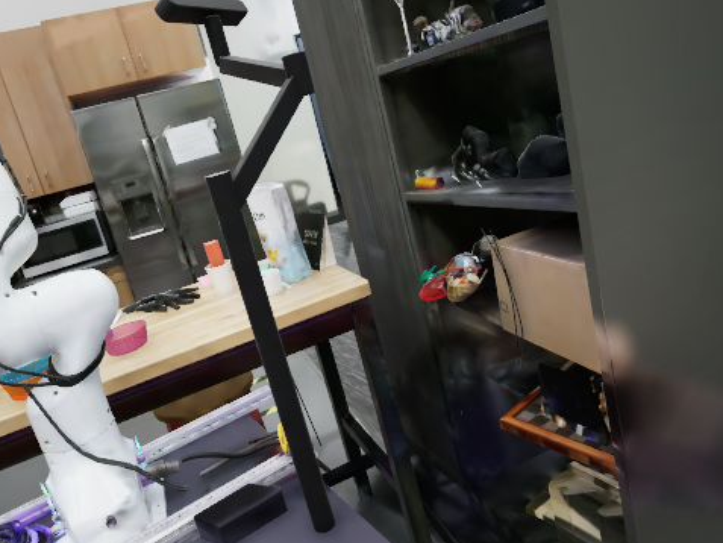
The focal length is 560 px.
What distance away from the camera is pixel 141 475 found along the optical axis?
873 millimetres

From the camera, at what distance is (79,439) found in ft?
2.723

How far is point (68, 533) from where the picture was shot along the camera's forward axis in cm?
84.5

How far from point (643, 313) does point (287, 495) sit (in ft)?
2.506

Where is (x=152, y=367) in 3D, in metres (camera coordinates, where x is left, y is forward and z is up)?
(0.479, 1.260, -0.219)

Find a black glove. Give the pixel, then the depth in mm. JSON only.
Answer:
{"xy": [162, 301], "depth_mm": 1642}

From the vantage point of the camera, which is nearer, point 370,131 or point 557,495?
point 557,495

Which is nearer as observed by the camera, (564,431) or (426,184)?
(564,431)

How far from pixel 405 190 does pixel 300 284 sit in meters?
0.457

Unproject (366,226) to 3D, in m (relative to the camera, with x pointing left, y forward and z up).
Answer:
(-0.014, 2.012, 0.164)

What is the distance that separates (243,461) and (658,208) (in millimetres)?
897

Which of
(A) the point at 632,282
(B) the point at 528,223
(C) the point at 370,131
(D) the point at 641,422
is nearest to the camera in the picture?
(A) the point at 632,282

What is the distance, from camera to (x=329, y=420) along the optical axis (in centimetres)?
281.3

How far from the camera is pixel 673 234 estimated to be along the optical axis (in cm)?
112.3

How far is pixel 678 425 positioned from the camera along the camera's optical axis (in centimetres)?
122.5

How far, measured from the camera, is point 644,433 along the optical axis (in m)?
1.192

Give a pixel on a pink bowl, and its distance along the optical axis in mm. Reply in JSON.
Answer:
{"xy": [115, 337], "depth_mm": 1418}

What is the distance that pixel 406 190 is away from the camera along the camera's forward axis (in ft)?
5.669

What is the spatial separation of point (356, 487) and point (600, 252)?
4.943 ft
